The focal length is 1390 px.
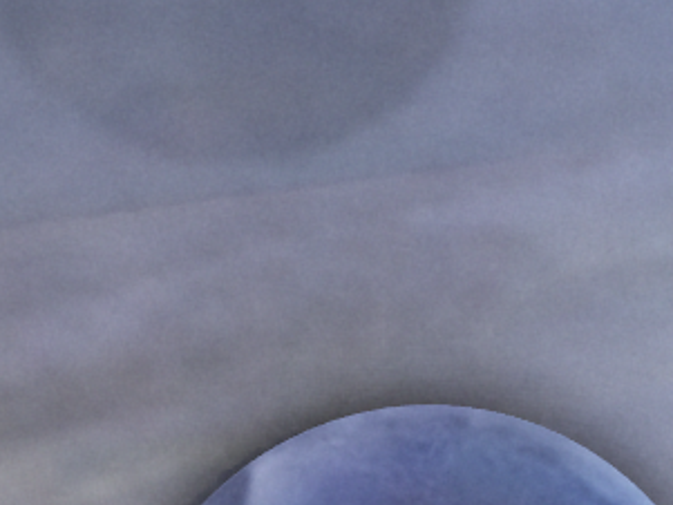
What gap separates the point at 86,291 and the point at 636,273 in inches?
2.79

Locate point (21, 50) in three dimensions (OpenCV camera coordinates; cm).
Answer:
(-2.6, -1.7, 12.1)

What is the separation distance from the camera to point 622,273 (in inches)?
7.22

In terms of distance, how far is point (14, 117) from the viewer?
0.131 meters

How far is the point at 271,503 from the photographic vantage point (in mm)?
168

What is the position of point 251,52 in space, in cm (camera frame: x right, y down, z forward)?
(-0.8, -1.8, 12.9)

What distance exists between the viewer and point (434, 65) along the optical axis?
13.8 cm

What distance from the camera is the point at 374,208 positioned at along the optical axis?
0.168 metres

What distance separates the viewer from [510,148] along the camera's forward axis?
16.1cm

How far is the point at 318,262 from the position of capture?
176 millimetres

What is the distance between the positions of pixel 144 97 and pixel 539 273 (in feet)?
0.227

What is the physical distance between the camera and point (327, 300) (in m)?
0.181

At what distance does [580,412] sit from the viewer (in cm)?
18.6

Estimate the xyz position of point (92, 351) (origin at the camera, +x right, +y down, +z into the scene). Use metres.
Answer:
(-0.031, 0.013, 0.181)
